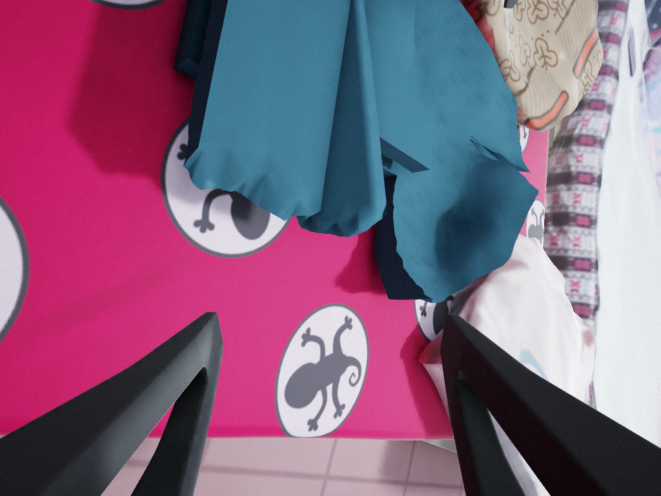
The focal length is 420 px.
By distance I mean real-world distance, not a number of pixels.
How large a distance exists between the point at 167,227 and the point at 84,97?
0.295ft

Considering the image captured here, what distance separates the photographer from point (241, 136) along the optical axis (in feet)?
0.82

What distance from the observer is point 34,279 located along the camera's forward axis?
230mm

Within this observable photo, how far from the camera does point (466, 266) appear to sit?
0.45 m

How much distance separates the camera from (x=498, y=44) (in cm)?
59.0

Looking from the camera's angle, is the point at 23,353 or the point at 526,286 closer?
the point at 23,353

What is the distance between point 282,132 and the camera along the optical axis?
271 millimetres

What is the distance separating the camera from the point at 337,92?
0.31 m

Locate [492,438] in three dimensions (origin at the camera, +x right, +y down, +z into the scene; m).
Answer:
(0.037, 0.044, 0.097)

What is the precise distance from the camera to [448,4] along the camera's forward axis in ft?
1.62

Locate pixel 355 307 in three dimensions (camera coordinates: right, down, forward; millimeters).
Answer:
(25, 59, 416)

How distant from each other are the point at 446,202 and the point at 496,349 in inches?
16.41

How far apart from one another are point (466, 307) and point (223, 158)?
37.1 centimetres

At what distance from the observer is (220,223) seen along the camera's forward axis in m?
0.31

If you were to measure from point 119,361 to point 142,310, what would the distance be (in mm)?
33

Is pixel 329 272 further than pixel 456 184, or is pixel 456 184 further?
pixel 456 184

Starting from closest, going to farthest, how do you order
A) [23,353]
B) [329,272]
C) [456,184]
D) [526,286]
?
[23,353], [329,272], [456,184], [526,286]

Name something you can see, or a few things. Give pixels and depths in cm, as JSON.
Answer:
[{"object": "teal garment", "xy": [269, 112], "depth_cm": 26.4}]
